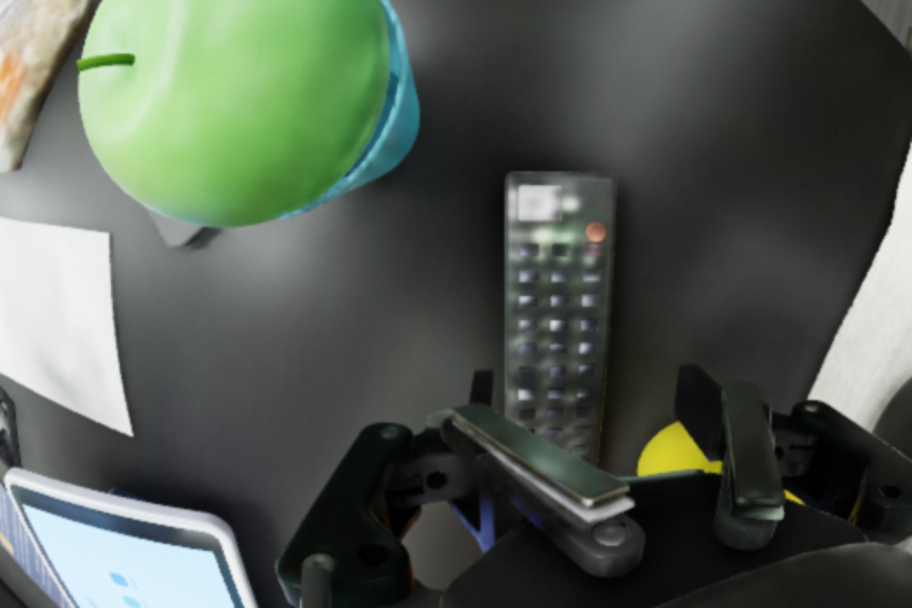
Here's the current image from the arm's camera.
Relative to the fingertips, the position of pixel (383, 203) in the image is higher.
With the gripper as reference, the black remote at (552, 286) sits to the left.
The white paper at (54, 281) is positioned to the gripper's left.
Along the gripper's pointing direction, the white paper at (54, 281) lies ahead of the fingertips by 4 cm.
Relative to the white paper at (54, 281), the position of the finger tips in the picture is lower.
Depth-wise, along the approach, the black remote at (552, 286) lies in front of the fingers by 2 cm.
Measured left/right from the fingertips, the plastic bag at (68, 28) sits 30 cm to the left.
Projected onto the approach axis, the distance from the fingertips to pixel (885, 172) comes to 5 cm.
